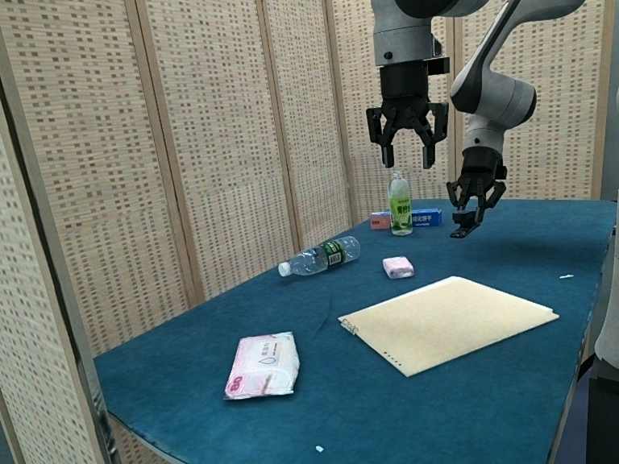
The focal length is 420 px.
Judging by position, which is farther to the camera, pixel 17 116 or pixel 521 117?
pixel 521 117

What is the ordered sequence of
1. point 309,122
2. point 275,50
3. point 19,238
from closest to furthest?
1. point 19,238
2. point 275,50
3. point 309,122

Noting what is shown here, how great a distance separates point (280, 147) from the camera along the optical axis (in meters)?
1.51

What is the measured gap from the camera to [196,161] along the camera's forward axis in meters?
1.23

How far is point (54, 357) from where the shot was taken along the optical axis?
598 millimetres

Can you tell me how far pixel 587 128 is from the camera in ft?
4.87

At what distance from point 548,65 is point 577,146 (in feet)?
1.00

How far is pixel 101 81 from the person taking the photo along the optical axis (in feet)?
3.28

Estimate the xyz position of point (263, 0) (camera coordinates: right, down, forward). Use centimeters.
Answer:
(-15.6, -78.0, 141.5)

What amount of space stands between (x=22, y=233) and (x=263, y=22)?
1.15 meters

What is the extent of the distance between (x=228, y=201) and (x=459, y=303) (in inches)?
31.73

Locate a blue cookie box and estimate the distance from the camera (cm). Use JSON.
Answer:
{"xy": [433, 221], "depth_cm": 130.0}

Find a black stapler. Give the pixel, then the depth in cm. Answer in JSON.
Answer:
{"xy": [468, 221], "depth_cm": 93.9}

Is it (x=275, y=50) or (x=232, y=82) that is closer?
(x=232, y=82)

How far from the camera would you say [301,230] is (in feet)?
5.41

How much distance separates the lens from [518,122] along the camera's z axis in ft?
3.06

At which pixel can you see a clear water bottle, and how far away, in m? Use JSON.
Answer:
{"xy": [338, 250], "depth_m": 1.042}

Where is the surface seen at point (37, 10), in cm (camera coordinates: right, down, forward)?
(-57.9, -47.1, 89.6)

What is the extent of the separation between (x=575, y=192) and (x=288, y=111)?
1101mm

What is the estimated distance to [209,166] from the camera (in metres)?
1.26
